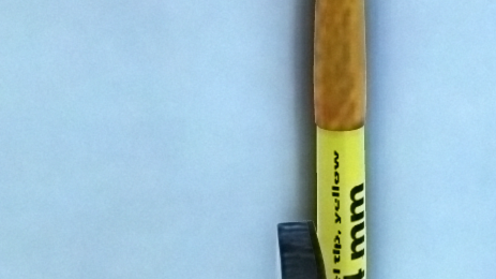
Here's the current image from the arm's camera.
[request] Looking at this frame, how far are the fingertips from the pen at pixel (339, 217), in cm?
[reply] The fingertips are 3 cm from the pen.
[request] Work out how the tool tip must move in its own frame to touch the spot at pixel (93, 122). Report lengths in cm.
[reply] You'd move 7 cm left, 1 cm up and 4 cm forward.
